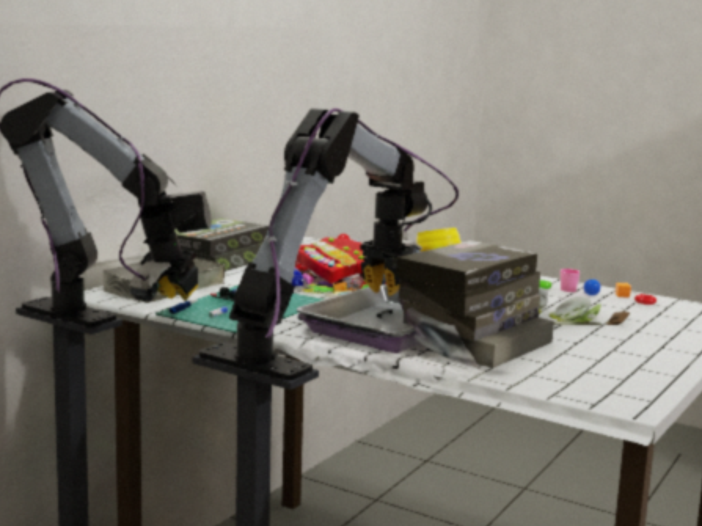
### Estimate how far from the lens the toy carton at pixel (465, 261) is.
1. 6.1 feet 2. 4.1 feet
1. 6.1 feet

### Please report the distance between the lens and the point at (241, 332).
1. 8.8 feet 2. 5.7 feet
2. 5.7 feet

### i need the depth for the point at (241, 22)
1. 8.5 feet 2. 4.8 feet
1. 8.5 feet

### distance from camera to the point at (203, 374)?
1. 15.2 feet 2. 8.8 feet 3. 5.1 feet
2. 8.8 feet

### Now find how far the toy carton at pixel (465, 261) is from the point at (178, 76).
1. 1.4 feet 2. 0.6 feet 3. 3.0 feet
3. 3.0 feet

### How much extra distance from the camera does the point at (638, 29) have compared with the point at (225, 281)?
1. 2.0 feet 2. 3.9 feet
2. 3.9 feet

